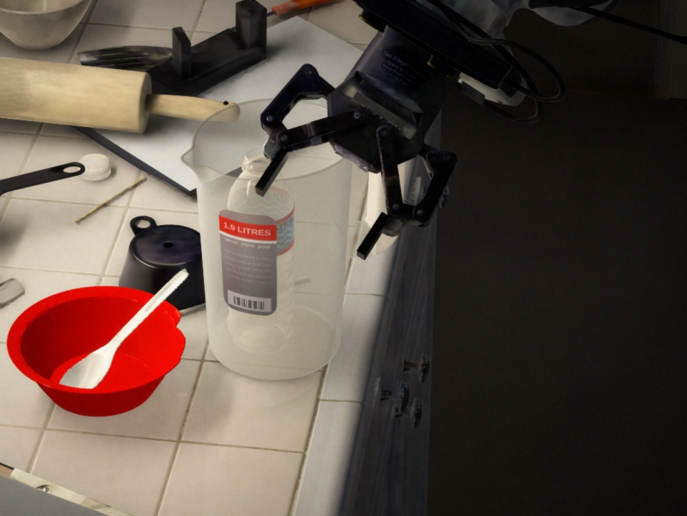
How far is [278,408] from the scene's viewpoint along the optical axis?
86.11 inches

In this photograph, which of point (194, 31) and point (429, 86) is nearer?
point (429, 86)

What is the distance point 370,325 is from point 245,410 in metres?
0.160

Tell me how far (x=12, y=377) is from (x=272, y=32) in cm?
60.7

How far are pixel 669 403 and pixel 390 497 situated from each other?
1150mm

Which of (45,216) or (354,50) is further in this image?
(354,50)

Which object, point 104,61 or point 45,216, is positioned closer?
point 45,216

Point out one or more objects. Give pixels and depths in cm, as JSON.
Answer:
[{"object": "wooden rolling pin", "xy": [51, 84], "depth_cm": 249.3}, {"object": "utensil", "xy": [160, 54], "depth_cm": 266.0}, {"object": "black stand", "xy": [201, 64], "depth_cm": 259.8}, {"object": "white plastic spoon", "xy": [78, 375], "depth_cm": 220.4}]

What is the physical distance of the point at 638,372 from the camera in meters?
3.764

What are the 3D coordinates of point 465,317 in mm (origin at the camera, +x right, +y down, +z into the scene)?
(179, 87, 3871)

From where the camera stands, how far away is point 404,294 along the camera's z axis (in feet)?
8.493

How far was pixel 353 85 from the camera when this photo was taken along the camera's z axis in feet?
6.644

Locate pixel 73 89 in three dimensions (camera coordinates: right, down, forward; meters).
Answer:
(-0.255, -0.159, 2.490)

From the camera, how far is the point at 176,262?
2291 millimetres

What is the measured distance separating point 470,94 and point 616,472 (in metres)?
1.622

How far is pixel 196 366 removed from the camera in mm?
2235

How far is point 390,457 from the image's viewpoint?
102.39 inches

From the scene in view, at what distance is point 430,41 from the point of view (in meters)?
1.943
